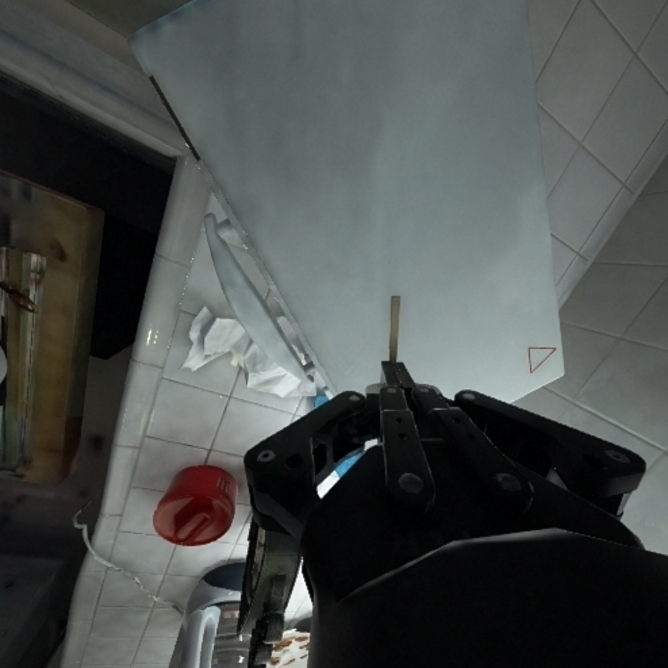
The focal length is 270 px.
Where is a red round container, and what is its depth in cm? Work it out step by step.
Position in the image: (175, 521)
Edges: (163, 494), (233, 517)
Apparent span = sqrt((233 - 163)^2 + (517 - 494)^2) = 74 px
Physical span: about 11.6 cm
Distance from the camera = focal length * physical span / apparent span = 270 * 11.6 / 74 = 42.3 cm
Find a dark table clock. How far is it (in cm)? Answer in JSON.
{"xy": [263, 578], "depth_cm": 32.9}
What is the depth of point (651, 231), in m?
0.39
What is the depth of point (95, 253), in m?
0.47
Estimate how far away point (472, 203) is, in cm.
19.5
